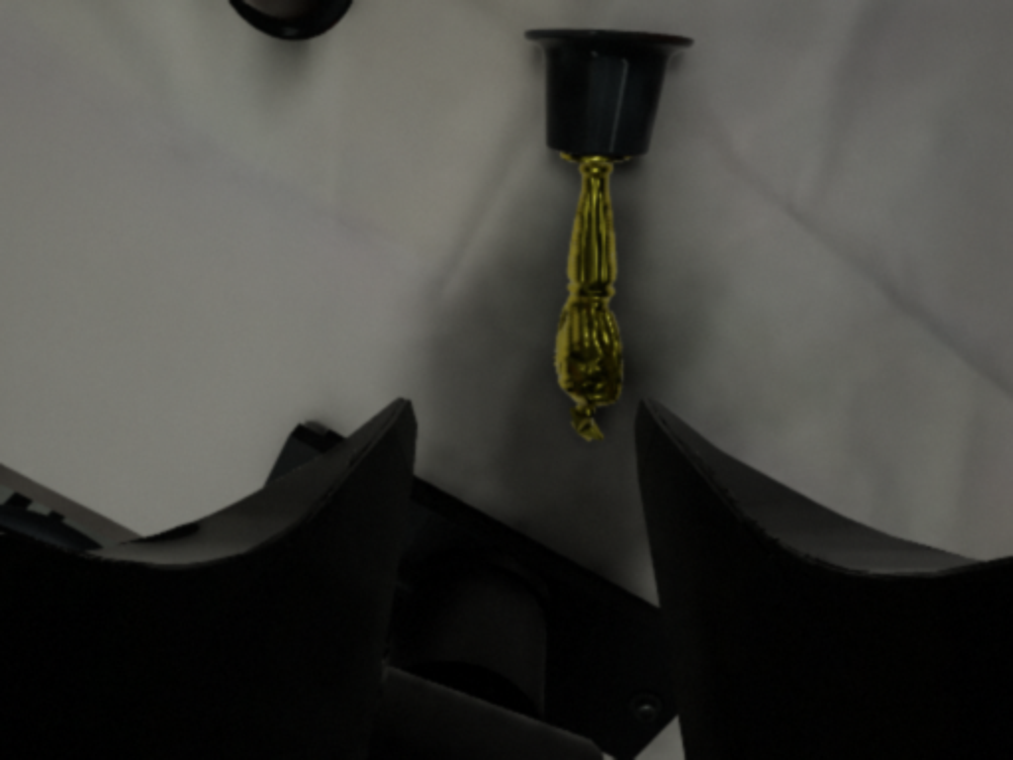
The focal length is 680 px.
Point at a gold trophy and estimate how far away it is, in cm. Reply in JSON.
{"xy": [586, 74], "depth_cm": 19.1}
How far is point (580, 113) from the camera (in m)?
0.196
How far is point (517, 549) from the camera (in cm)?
28.5
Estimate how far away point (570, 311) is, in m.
0.239
